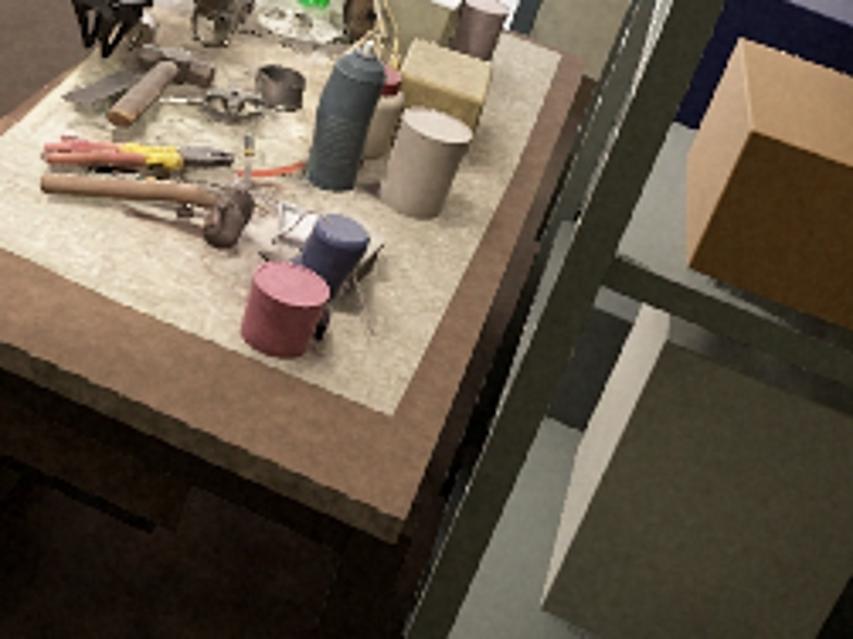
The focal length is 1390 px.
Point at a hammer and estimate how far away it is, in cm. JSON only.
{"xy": [154, 83], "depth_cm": 188.3}
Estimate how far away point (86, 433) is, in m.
1.39
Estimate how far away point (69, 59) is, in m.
3.33
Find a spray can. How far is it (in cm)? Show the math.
Pixel: (331, 134)
Edge pixels: (323, 190), (365, 44)
Size in pixels = √((365 − 323)² + (190 − 44)²) = 152 px
True size ≈ 20.1 cm
Depth = focal length × true size / size in pixels = 1390 × 20.1 / 152 = 183.8 cm
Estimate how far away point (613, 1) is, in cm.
384.5
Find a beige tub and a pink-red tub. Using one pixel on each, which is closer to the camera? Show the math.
Beige tub: pixel (419, 195), depth ≈ 180.8 cm
Pink-red tub: pixel (283, 287), depth ≈ 144.1 cm
Compare the depths: 144.1 < 180.8
Answer: pink-red tub
